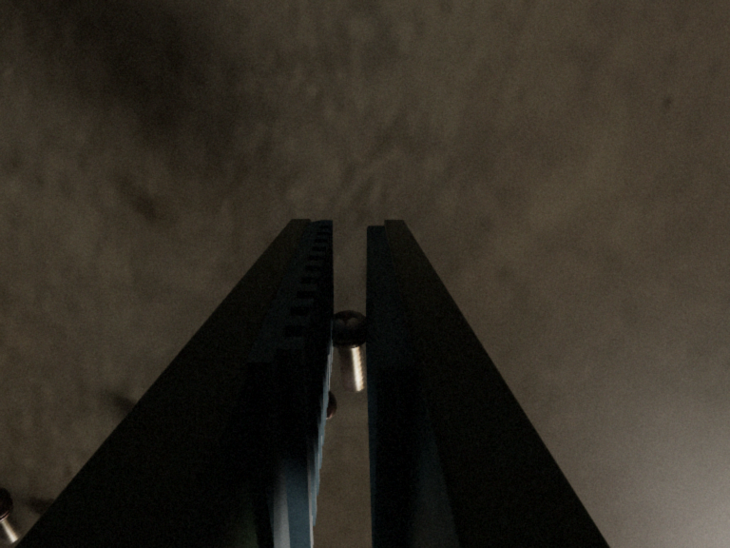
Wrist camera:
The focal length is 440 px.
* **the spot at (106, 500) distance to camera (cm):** 2.1
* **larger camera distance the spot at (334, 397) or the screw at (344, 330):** spot at (334, 397)
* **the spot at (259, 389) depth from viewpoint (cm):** 3.3
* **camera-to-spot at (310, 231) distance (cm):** 6.9
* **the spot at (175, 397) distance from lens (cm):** 2.9
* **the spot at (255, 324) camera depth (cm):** 3.8
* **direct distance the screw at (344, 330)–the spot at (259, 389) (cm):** 4.2
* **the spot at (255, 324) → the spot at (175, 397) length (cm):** 1.1
